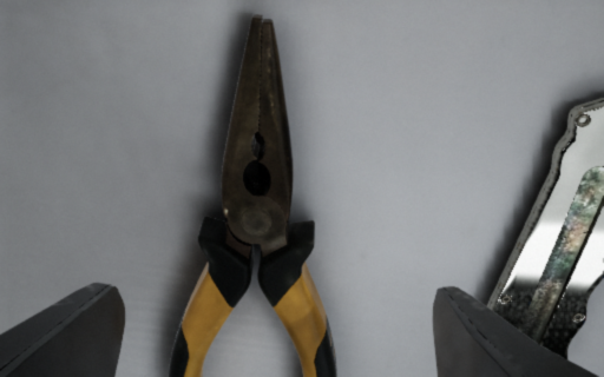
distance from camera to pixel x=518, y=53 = 194 millimetres.
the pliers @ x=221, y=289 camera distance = 216 millimetres.
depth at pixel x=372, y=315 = 238 millimetres.
